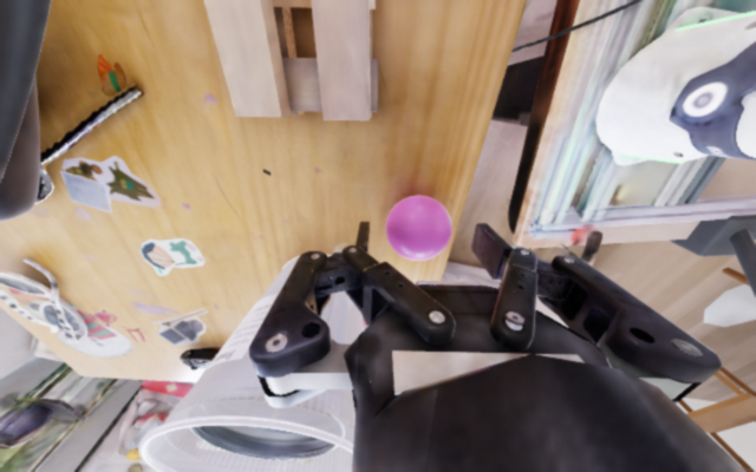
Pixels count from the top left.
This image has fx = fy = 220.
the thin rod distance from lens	15.2 cm
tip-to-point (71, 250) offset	33.1 cm left / 4.1 cm down / 3.3 cm forward
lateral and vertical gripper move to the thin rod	23.5 cm left / 6.7 cm up
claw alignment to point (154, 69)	17.4 cm left / 10.2 cm up
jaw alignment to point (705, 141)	31.8 cm right / 5.2 cm up
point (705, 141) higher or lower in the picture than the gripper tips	higher
